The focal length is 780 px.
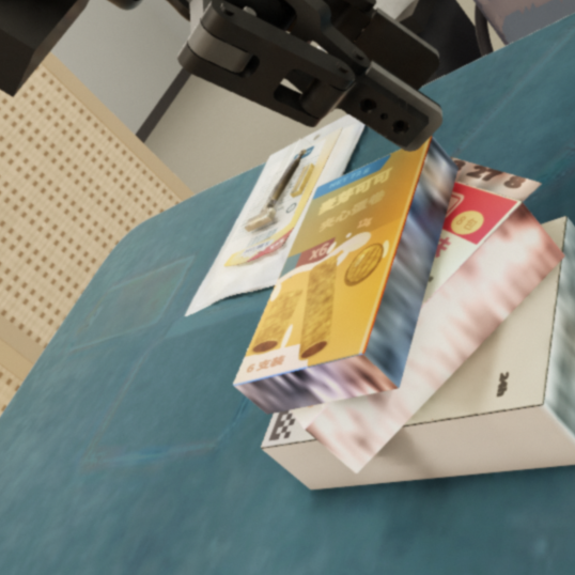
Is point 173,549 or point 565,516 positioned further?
point 173,549

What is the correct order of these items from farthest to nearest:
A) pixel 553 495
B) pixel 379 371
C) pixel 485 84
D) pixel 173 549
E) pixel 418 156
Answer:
1. pixel 485 84
2. pixel 173 549
3. pixel 418 156
4. pixel 553 495
5. pixel 379 371

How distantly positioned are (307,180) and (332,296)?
1.374 feet

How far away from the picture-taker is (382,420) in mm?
387

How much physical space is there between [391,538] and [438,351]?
10.7 centimetres

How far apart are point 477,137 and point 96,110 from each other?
1.051 meters

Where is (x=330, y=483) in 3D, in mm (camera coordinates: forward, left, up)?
(469, -26, -116)

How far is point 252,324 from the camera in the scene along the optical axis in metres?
0.682

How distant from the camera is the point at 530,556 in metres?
0.355

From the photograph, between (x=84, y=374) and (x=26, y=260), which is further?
(x=26, y=260)

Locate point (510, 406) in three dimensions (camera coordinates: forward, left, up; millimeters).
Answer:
(353, -100, -53)

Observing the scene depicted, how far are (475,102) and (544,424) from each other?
0.395 meters

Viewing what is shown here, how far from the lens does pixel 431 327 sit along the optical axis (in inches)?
14.94

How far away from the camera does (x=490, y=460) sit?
15.37 inches

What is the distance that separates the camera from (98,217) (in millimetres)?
1478

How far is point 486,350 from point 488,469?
6.2cm

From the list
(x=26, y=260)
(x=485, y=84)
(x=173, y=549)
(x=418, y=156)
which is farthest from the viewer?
(x=26, y=260)

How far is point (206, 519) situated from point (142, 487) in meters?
0.105

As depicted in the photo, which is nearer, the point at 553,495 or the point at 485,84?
the point at 553,495

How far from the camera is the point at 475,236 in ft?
1.251

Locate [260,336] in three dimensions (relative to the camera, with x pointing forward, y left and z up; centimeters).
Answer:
(40.5, 1.4, -2.5)

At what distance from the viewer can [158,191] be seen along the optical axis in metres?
1.582

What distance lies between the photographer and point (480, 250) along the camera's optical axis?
0.375m
